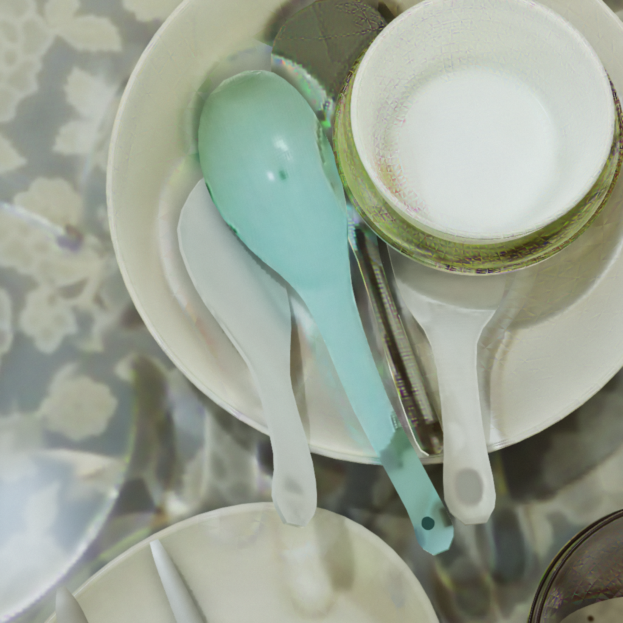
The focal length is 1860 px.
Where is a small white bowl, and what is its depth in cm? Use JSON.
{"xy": [521, 130], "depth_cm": 75.7}
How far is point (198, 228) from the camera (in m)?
0.772
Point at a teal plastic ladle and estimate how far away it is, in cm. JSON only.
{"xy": [275, 134], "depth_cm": 78.2}
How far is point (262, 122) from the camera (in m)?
0.782
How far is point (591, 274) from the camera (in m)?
0.774
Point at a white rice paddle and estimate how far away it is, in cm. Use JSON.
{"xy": [245, 294], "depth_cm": 76.8}
